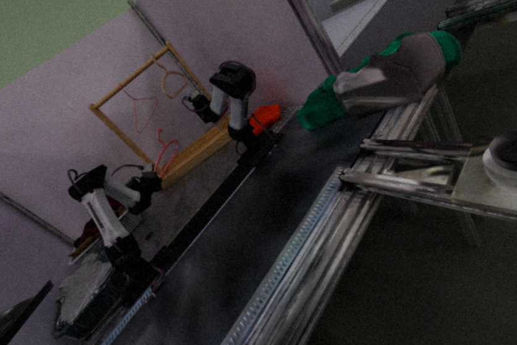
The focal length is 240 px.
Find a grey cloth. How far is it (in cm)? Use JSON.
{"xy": [71, 294], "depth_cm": 85.5}
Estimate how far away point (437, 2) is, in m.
1.044
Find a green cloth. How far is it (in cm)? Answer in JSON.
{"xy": [324, 103], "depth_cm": 80.6}
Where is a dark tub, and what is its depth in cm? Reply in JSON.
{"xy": [87, 317], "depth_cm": 75.6}
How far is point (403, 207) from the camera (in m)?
1.225
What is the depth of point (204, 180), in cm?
113.3
